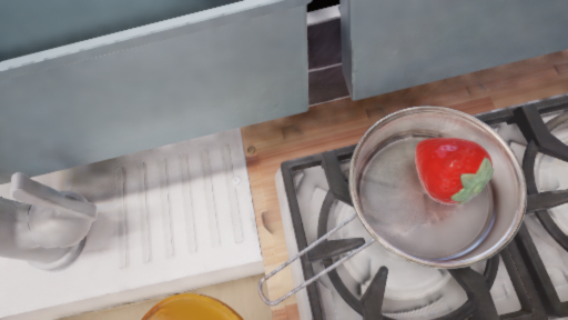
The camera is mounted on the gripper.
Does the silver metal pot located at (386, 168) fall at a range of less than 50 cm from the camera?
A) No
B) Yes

B)

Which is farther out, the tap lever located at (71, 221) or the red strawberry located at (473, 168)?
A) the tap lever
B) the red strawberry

A)

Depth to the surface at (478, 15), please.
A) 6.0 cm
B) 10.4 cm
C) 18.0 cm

C)

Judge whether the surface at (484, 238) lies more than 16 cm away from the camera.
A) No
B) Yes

B)

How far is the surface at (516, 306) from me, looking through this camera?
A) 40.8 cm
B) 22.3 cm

B)

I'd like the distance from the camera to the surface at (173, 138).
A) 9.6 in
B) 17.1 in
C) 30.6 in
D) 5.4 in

A)

